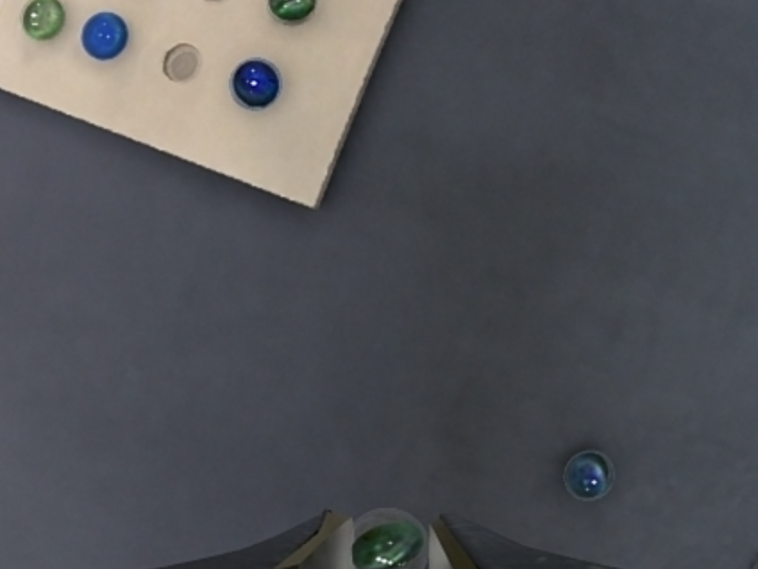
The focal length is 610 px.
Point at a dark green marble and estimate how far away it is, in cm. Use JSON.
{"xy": [294, 0], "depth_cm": 14.2}
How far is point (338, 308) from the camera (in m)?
0.16
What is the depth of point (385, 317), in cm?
15.9
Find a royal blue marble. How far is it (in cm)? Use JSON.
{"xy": [252, 83], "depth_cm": 14.2}
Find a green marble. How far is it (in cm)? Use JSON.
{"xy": [374, 541], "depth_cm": 8.9}
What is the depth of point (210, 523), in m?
0.16
